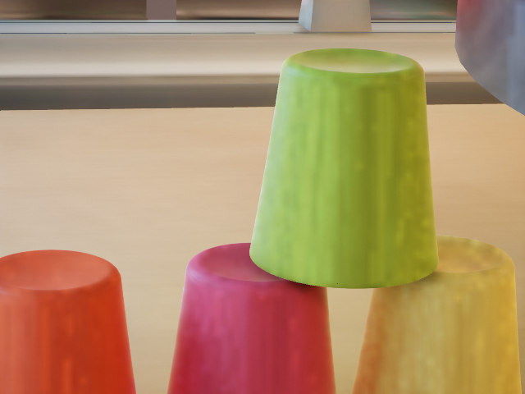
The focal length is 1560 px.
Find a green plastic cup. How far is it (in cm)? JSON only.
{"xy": [356, 227], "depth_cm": 58.6}
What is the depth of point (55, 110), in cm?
119.0
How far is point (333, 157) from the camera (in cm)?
58.2
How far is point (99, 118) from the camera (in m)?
1.17
